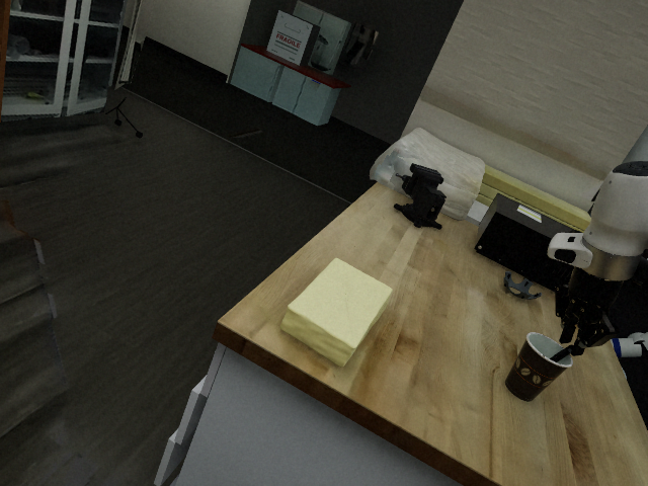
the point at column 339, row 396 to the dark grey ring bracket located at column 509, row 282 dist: 82cm
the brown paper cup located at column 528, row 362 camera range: 89cm
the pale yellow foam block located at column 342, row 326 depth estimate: 81cm
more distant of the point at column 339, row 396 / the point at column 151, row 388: the point at column 151, row 388
